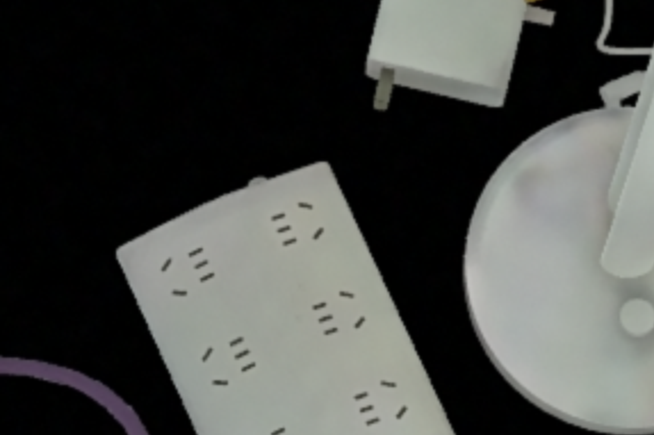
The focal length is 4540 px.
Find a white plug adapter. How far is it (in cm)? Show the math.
Location: (429, 5)
Opposite edges: (374, 29), (512, 61)
Span in the image = sqrt((512 - 374)^2 + (61 - 29)^2) = 142 px
Actual span ≈ 6.5 cm
Depth = focal length * actual span / span in the image = 4540 * 6.5 / 142 = 207.8 cm
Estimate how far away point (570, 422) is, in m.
2.055
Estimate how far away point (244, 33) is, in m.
2.097
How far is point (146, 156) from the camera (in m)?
2.079
